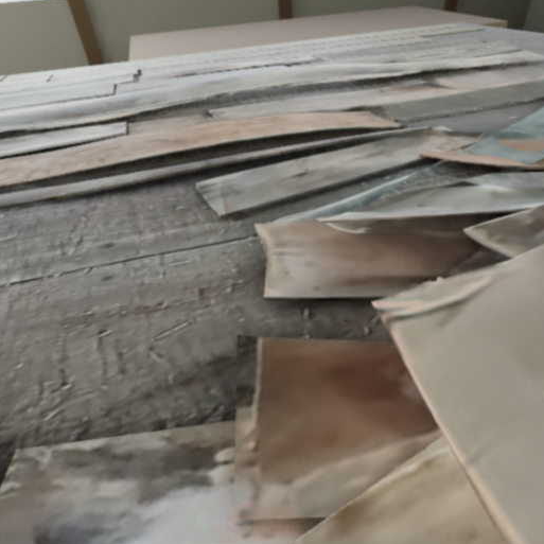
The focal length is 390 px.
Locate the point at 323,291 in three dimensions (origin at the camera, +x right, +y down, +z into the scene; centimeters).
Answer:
(3.6, 1.4, 26.5)

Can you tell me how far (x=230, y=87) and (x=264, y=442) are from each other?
1.871 ft

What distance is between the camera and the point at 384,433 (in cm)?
18.3

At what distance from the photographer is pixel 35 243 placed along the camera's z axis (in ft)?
1.163

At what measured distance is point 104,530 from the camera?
6.40 inches

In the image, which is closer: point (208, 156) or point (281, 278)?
point (281, 278)

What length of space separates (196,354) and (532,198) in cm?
26.9

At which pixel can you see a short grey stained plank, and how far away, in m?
(122, 494), 0.174 m

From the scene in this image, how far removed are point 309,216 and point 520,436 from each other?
0.261 meters

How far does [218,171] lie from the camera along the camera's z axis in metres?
0.457

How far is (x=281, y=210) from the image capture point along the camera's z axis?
0.377 meters

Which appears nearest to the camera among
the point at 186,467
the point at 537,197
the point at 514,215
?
the point at 186,467

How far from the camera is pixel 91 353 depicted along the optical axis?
24.7cm

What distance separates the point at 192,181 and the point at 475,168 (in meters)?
0.304

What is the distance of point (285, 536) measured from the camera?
15.4 cm

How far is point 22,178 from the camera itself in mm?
454

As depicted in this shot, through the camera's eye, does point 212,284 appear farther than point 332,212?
No

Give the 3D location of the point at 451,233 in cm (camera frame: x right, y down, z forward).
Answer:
(14.4, -3.0, 31.0)
